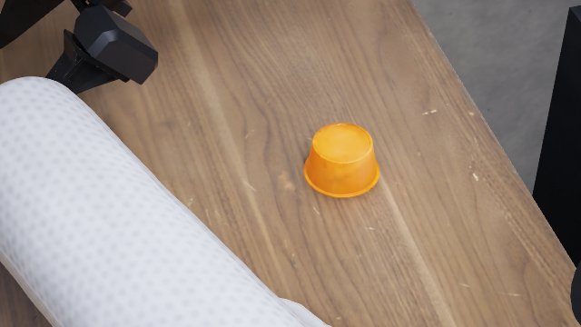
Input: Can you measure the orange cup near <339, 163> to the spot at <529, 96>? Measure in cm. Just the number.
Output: 96.8
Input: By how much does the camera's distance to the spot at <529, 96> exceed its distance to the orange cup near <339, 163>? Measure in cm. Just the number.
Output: 90.3
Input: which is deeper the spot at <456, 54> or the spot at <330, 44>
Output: spot at <456, 54>
